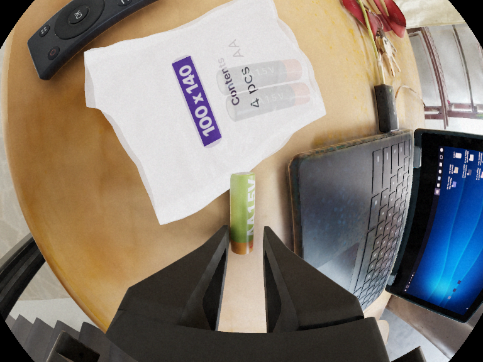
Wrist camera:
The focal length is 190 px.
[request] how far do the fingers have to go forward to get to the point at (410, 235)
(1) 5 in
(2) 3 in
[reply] (2)
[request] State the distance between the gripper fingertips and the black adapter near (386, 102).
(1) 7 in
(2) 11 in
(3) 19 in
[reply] (1)
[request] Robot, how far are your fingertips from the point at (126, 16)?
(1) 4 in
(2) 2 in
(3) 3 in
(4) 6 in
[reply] (4)
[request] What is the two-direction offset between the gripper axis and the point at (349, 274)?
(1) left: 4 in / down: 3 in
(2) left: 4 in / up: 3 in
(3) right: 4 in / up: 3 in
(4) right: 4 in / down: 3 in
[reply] (4)
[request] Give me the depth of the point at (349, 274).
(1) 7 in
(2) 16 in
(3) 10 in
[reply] (1)
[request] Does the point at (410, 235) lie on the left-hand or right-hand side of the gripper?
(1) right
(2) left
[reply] (1)
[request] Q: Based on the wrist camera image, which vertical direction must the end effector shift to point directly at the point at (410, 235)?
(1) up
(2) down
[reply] (2)
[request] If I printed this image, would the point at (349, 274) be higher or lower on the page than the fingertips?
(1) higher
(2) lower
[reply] (2)
